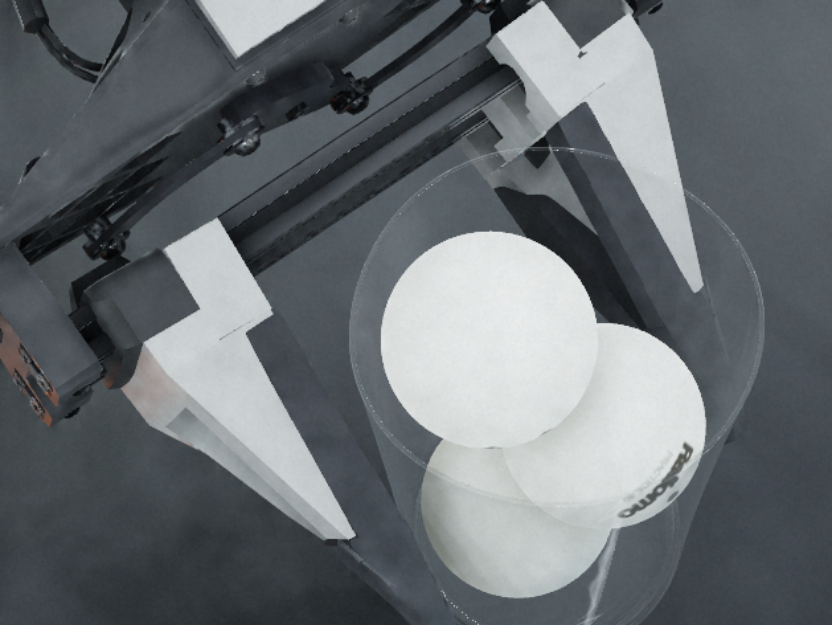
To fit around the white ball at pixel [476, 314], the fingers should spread 39 millimeters.
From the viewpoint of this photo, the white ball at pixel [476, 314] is 500 millimeters away.
